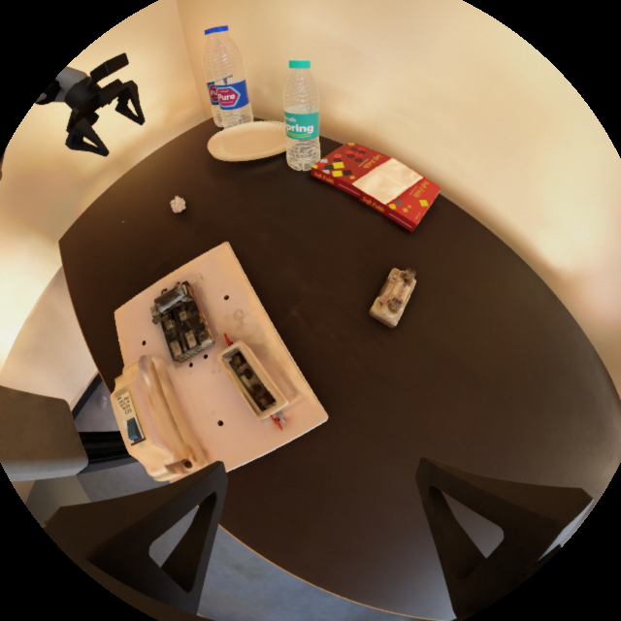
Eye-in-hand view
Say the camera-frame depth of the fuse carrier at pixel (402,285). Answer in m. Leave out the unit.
0.282
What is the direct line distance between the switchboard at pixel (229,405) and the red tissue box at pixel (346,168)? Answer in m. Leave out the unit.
0.406
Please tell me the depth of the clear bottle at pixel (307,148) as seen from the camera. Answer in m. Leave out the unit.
0.343
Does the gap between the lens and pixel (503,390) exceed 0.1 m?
yep
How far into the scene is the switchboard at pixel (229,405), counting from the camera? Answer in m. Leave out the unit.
0.212
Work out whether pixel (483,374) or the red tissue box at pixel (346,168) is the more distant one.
red tissue box at pixel (346,168)
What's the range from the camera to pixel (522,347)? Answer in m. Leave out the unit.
0.268
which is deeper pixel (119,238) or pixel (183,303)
pixel (119,238)
